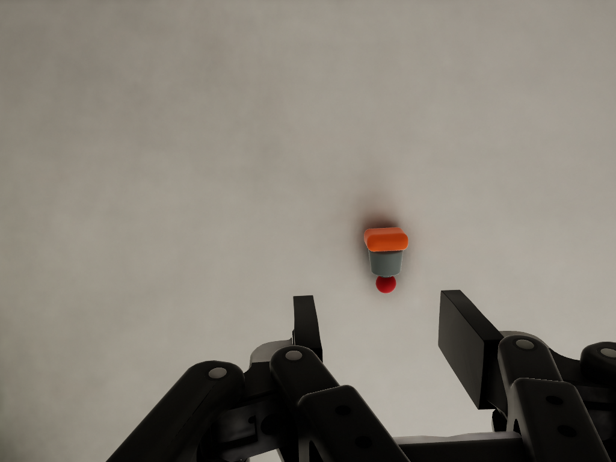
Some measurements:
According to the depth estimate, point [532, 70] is 21.8cm from the camera.
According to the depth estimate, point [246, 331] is 24.9cm from the camera.
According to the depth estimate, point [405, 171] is 22.9cm from the camera.
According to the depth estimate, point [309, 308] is 15.3cm from the camera.
